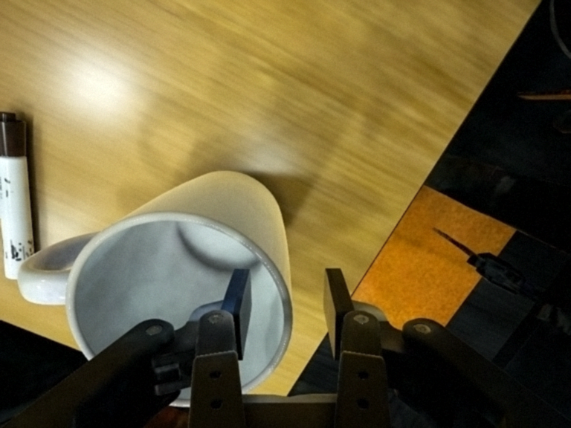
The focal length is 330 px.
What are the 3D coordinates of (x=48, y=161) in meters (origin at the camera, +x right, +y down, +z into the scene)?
(-0.170, -0.038, 0.236)

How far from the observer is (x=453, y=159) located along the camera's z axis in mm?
712

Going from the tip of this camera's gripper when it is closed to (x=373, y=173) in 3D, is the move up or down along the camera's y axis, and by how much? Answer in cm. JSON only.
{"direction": "up", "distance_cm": 6.4}

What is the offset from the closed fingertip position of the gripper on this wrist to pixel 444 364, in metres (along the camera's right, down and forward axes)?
(0.044, 0.008, -0.065)

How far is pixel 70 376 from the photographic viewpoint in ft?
0.287

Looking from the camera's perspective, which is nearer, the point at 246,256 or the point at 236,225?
the point at 236,225

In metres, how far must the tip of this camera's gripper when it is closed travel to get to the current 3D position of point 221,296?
0.079

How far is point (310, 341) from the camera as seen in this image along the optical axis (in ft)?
0.922

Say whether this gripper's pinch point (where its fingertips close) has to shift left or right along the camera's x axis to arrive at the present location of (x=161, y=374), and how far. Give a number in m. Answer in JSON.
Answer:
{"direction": "left", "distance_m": 0.041}

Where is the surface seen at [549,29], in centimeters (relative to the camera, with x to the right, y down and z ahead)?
(73.5, -51.4, 91.8)

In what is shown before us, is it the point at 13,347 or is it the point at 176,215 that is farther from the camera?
the point at 13,347

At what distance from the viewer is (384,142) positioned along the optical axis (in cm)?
23.2

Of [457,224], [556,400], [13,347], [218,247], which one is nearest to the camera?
[218,247]

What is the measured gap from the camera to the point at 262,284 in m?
0.216

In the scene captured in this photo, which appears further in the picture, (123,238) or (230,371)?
(123,238)

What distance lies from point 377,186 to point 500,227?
41.77 inches

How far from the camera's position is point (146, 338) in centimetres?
10.1

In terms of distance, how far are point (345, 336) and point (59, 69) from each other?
0.799 feet

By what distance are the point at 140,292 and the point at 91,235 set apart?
0.045m

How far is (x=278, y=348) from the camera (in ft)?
0.448

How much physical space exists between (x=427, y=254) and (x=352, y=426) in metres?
1.146

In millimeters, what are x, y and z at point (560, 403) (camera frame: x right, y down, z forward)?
(285, 196, 341)

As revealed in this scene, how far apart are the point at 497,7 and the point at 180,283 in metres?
0.267

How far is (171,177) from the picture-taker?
239mm

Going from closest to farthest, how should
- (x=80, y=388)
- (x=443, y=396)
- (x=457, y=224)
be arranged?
(x=80, y=388), (x=443, y=396), (x=457, y=224)

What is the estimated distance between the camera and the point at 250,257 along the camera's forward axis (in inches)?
9.80

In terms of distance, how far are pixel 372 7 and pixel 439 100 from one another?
0.074m
